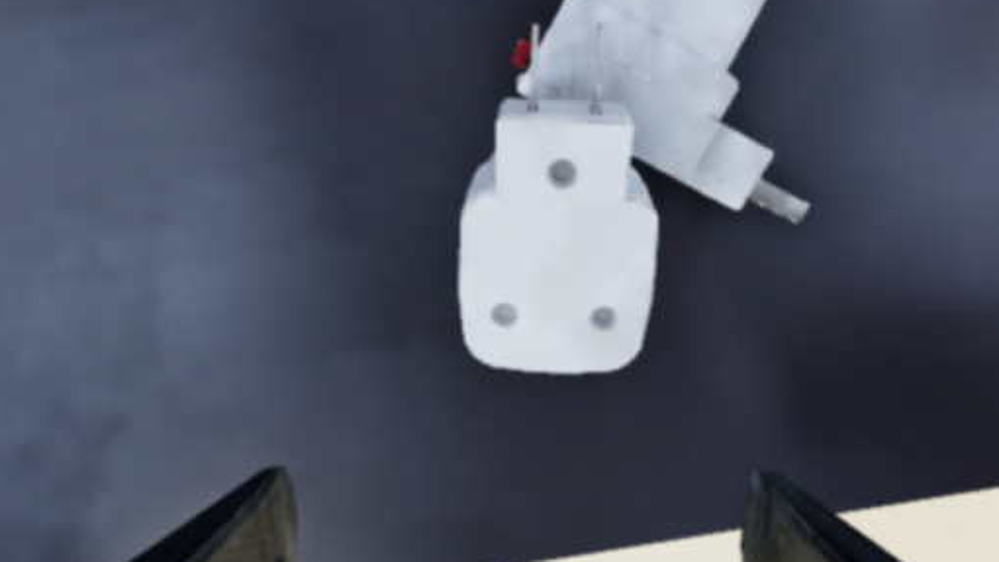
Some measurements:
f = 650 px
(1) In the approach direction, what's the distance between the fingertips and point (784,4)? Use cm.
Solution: 11.6 cm forward.
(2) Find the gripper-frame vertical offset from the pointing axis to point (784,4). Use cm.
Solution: It's 6.1 cm up.
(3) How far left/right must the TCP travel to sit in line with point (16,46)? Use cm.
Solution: That's 13.8 cm left.
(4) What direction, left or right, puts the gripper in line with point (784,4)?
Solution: I'm going with right.
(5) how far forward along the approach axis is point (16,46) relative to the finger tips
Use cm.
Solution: Around 12.0 cm to go.
